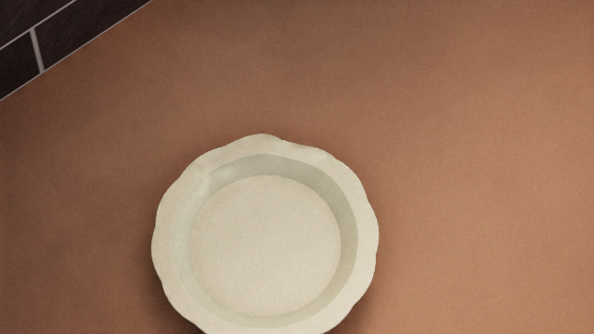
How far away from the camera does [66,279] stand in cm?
102.9

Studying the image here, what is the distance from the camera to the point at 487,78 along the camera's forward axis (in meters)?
1.065

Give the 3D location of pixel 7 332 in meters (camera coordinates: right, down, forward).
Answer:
(-0.125, 0.071, 1.020)

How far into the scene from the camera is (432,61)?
3.502ft

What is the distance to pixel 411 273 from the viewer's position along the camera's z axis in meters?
1.031

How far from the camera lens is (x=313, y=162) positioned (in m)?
1.014

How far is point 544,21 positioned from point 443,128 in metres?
0.071

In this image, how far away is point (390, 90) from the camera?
1.062 metres

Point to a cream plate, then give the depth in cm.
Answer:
(267, 208), 101.2 cm

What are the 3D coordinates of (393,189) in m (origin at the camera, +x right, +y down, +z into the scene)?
(0.042, 0.010, 1.045)

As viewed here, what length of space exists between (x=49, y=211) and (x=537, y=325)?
0.219 metres

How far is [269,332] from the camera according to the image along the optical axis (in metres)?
0.984

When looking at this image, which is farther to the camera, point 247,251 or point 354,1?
point 354,1

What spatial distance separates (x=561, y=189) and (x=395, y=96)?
3.35 inches

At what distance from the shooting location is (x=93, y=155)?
1.050 metres

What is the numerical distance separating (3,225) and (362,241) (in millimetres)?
161
